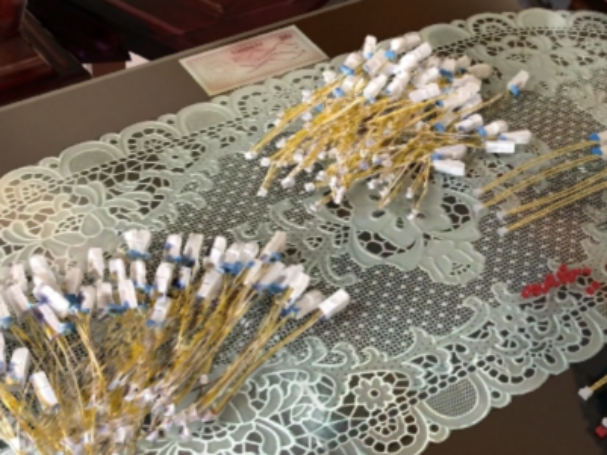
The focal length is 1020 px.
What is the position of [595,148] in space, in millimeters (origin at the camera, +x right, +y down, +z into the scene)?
(262, -71, 909)

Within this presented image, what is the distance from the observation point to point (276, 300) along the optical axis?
2.445 feet

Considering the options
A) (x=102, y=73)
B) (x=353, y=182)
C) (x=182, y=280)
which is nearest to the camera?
(x=182, y=280)

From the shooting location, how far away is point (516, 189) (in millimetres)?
865

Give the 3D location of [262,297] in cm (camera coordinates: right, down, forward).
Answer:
(-3.0, 5.1, 75.1)

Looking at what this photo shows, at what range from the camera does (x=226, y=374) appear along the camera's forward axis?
0.710 metres

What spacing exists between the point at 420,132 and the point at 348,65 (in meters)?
0.116

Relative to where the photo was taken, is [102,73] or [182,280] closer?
[182,280]

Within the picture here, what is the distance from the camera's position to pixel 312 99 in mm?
930

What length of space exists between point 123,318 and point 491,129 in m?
0.377

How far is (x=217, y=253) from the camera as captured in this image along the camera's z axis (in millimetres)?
782

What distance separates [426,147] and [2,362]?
15.76 inches

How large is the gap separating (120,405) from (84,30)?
0.843m

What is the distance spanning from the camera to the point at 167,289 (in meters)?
0.755

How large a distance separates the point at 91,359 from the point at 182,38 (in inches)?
26.57

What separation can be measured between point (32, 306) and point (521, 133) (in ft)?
1.483

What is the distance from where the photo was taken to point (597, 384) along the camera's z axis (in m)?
0.722

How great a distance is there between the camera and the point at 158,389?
69.3 cm

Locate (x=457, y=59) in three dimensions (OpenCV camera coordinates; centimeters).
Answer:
(14.9, -16.2, 98.5)

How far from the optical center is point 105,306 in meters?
0.729

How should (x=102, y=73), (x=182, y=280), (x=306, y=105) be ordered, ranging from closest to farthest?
(x=182, y=280)
(x=306, y=105)
(x=102, y=73)

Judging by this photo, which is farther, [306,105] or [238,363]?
[306,105]

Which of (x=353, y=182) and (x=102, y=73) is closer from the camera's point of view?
(x=353, y=182)
